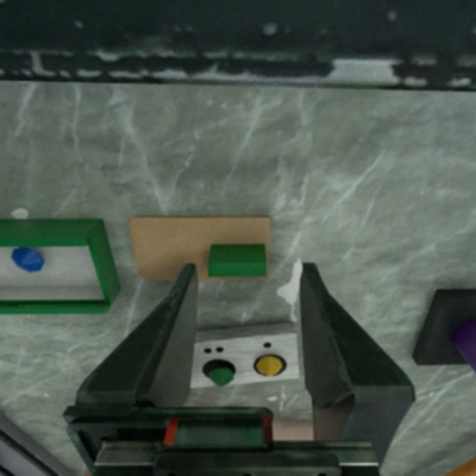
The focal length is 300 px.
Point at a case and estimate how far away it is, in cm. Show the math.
Location: (68, 258)
Endpoints: (17, 219), (18, 313)
Apparent size = sqrt((18 - 17)^2 + (313 - 219)^2) = 94 px
Real size: about 5.9 cm
Distance from the camera = focal length * real size / apparent size = 300 * 5.9 / 94 = 18.8 cm
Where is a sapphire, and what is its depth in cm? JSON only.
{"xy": [25, 258], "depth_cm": 18.1}
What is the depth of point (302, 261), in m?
0.20
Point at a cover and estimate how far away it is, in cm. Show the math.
Location: (246, 235)
Endpoints: (133, 248), (269, 248)
Apparent size = 269 - 133 = 136 px
Real size: about 8.6 cm
Distance from the camera = focal length * real size / apparent size = 300 * 8.6 / 136 = 19.0 cm
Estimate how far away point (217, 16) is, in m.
0.13
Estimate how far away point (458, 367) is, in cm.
25.5
